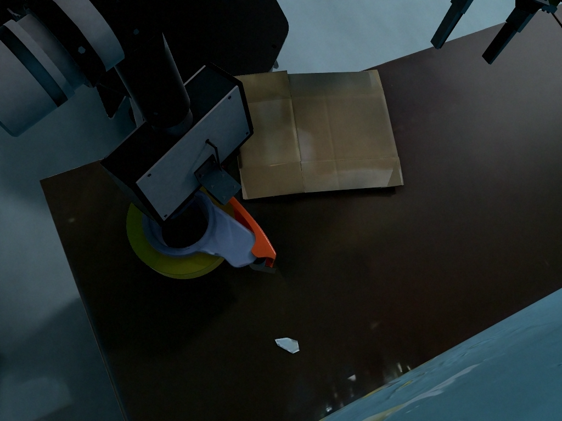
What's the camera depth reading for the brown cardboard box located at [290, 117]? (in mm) 701
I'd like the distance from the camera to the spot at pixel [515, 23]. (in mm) 580
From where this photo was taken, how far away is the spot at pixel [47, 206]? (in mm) 1386
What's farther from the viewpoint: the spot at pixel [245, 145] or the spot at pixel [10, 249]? spot at pixel [10, 249]
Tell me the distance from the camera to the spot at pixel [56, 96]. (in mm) 307
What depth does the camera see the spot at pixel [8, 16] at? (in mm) 369
